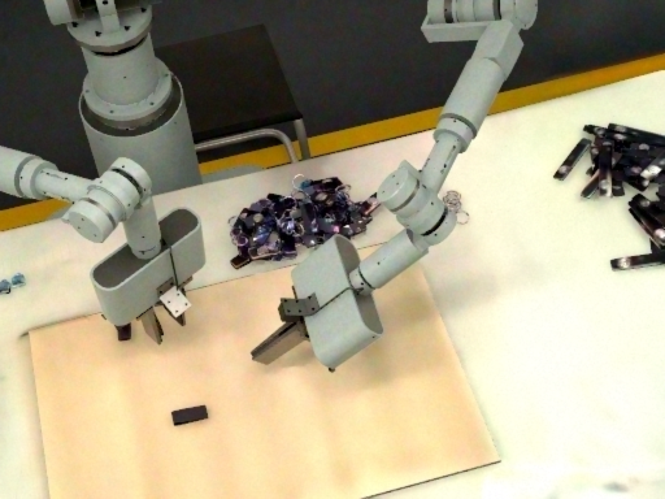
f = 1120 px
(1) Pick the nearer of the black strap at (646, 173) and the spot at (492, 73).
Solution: the spot at (492, 73)
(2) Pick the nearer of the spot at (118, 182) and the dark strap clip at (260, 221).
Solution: the spot at (118, 182)
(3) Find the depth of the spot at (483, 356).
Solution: roughly 1.56 meters
